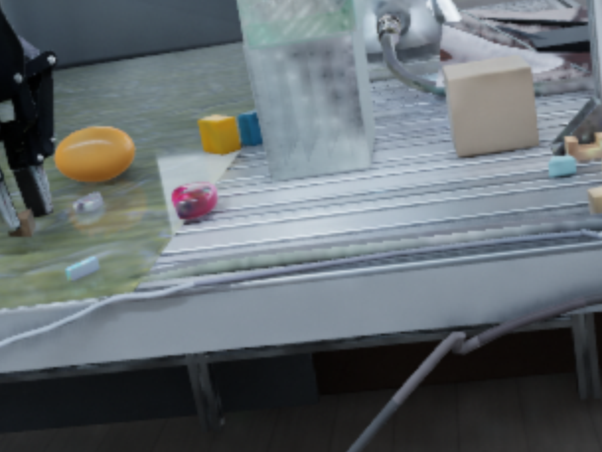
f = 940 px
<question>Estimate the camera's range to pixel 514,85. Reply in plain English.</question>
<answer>Its depth is about 67.7 centimetres.</answer>
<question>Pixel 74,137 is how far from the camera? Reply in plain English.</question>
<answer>80.2 centimetres or so.</answer>
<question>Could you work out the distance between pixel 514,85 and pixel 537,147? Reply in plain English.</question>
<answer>About 5.0 centimetres.</answer>
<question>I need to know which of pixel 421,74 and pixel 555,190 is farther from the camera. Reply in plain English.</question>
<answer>Looks like pixel 421,74.</answer>
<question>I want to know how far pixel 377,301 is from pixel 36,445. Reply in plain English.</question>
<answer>Looks like 163.2 centimetres.</answer>
